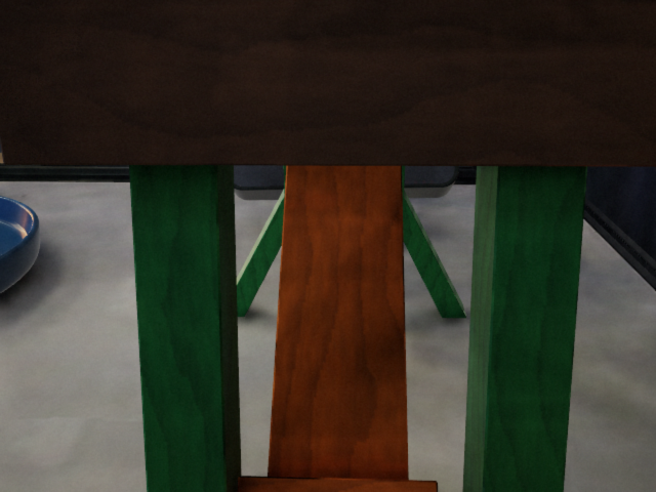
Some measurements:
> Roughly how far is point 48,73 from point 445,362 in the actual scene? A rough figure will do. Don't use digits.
Thirty centimetres
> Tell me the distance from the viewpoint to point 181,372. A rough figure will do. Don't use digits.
Ten centimetres
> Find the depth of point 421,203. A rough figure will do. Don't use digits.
Sixty-three centimetres
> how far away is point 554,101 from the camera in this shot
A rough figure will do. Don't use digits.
Nine centimetres
